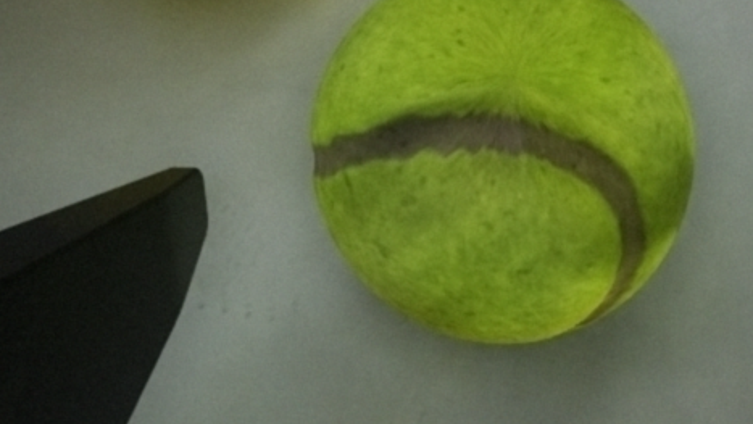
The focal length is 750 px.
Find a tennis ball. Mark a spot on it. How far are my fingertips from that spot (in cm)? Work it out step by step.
Where the fingertips would meet: pixel (497, 208), depth ≈ 11.2 cm
Tennis ball: pixel (505, 110), depth ≈ 9.7 cm
Ahead = object depth - fingertip depth = 9.7 - 11.2 = -1.5 cm
Right of the fingertips ≈ 0.0 cm
Down from the fingertips ≈ -1.4 cm
Straight-line distance = √(ahead² + right² + down²) = √((-1.5)² + 0.0² + (-1.4)²) = 2.1 cm
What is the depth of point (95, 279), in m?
0.08
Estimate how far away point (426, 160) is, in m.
0.10
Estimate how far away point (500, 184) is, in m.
0.10
